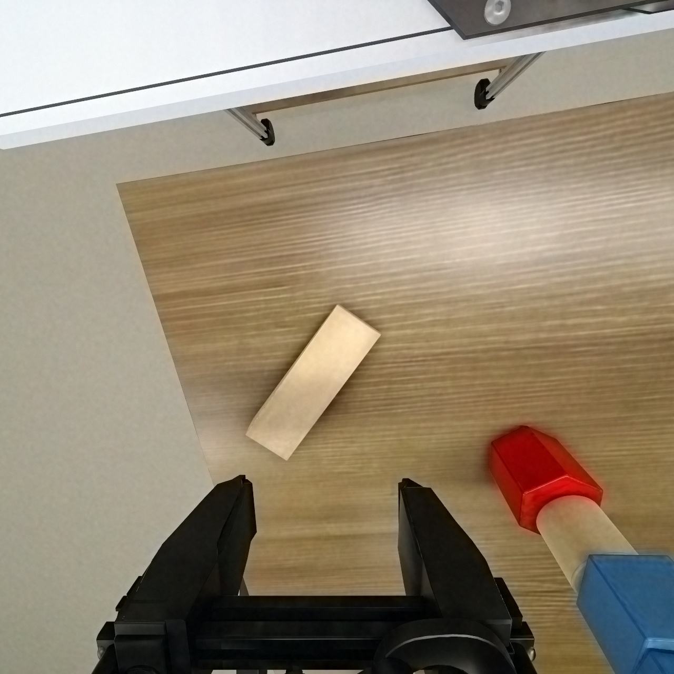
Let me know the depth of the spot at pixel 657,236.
about 0.156m

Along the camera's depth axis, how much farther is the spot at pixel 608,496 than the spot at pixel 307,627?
about 0.129m

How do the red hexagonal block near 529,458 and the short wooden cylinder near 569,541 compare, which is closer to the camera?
the short wooden cylinder

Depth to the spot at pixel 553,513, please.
about 0.156m

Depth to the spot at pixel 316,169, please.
about 0.156m

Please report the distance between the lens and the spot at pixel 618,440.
about 0.193m

